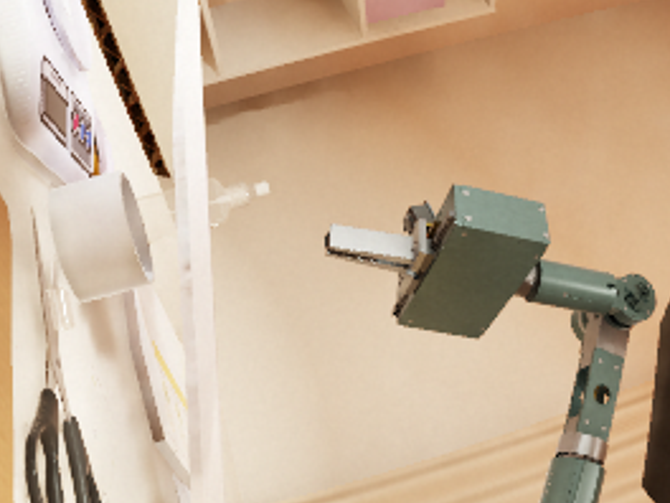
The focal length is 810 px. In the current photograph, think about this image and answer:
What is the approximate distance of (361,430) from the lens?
78.03 inches

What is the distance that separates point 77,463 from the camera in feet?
1.230

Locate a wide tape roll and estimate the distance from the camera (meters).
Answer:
(102, 229), 0.476 meters

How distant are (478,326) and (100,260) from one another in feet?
1.238

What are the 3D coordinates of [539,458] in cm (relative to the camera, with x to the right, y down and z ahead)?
(48.5, 48.5, 181.9)

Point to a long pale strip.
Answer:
[204,499]

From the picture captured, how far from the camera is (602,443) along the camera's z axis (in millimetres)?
685

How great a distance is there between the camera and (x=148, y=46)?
119 millimetres

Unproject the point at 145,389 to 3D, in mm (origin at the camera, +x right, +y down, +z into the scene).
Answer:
(-149, 112, 625)

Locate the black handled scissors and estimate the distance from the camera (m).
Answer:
[49, 402], 0.353 m

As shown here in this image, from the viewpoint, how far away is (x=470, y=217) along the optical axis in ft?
2.055

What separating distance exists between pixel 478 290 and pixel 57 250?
364 millimetres

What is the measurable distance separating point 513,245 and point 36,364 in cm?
39.3

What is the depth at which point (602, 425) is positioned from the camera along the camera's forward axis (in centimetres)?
69.9

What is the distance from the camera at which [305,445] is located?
6.460ft

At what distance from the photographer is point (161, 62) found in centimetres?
12.7
